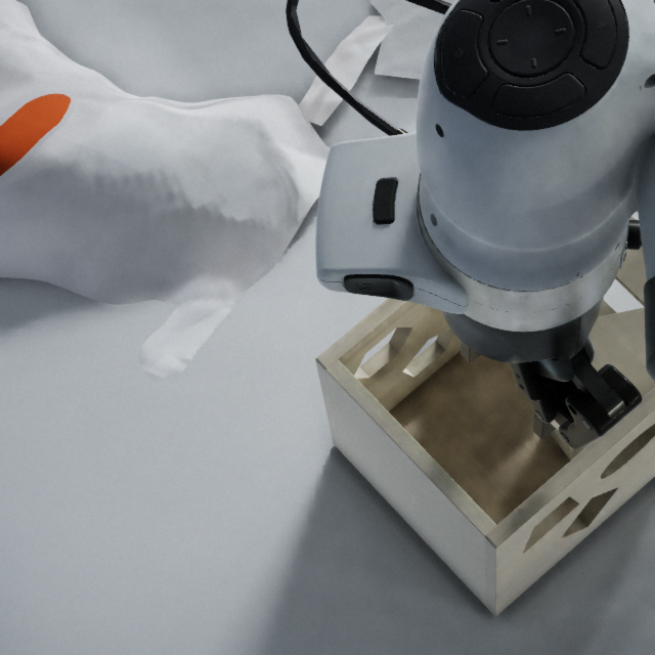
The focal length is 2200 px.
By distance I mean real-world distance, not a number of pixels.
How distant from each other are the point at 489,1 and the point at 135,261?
0.562 metres

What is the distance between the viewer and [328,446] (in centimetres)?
128.4

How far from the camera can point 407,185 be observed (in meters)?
0.925

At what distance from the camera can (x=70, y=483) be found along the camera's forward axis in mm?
1287

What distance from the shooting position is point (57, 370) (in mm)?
1313

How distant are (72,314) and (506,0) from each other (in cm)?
58.7

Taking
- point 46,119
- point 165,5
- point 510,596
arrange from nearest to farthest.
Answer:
point 510,596, point 46,119, point 165,5

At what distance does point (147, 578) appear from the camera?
1.262 metres

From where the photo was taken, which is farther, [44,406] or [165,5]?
[165,5]

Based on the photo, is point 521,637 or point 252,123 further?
point 252,123

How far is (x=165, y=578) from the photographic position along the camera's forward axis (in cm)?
126.2

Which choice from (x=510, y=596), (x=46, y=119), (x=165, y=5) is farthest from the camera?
(x=165, y=5)

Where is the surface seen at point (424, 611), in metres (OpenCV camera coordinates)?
(0.055, 0.161, 1.244)

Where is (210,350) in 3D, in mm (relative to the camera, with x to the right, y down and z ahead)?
(-70, 14, 1311)

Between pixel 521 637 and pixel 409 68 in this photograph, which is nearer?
pixel 521 637

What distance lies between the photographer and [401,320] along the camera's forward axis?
3.861 feet

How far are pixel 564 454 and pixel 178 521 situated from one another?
22.6cm

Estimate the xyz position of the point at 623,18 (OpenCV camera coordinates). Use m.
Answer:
(0.106, -0.110, 0.783)

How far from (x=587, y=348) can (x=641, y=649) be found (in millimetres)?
292

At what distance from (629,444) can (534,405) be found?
0.468 ft

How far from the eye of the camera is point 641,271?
3.847ft

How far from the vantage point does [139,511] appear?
4.191 feet
